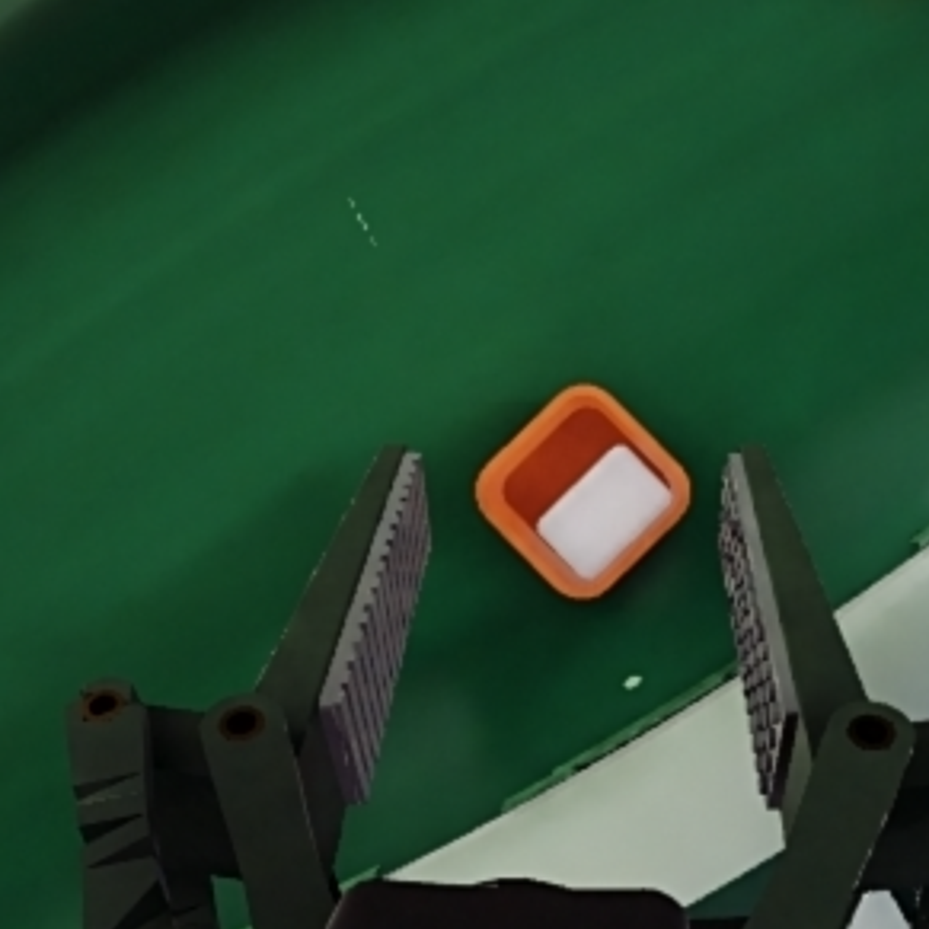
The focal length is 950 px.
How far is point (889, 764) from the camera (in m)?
0.098
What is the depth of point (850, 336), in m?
0.216
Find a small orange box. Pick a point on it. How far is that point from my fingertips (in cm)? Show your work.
Where the fingertips would meet: pixel (573, 493), depth ≈ 18.2 cm
Small orange box: pixel (585, 518), depth ≈ 17.9 cm
Forward = object depth − fingertip depth = 17.9 − 18.2 = -0.3 cm
Right of the fingertips ≈ 0.2 cm
Down from the fingertips ≈ 0.4 cm
Distance = √(forward² + right² + down²) = √((-0.3)² + 0.2² + 0.4²) = 0.5 cm
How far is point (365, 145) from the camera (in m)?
0.222
